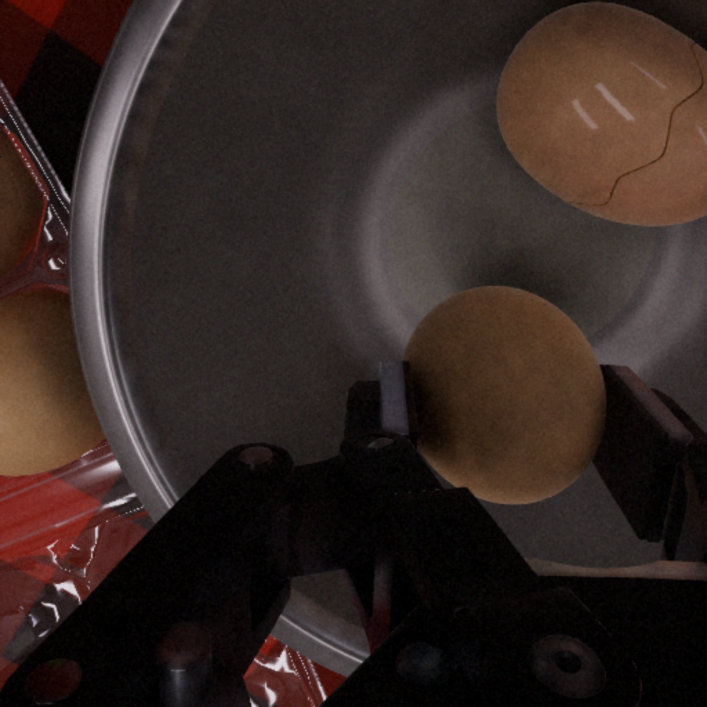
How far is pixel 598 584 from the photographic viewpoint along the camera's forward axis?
0.298ft

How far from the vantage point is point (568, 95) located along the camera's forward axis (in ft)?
0.509

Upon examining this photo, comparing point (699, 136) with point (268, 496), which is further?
point (699, 136)

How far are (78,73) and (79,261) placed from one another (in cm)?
8.5

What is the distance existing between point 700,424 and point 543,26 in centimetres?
11.6

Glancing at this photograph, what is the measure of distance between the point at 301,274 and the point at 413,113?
5.2 cm

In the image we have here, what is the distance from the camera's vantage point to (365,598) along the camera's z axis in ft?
0.375

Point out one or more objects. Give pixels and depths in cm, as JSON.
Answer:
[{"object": "egg", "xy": [519, 402], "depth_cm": 13.5}]

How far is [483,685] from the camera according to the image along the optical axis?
0.071 metres

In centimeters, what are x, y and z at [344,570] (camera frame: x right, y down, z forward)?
(-0.2, 3.6, 12.2)

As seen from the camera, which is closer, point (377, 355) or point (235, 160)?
point (235, 160)

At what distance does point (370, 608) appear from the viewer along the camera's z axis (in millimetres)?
112

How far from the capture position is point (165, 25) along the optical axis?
0.121 m

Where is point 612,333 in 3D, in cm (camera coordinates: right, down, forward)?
(7.7, -0.6, 21.8)

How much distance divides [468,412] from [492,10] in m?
0.104

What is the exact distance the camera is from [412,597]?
99 mm

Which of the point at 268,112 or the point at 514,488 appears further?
the point at 268,112

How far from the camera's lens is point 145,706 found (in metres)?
0.078
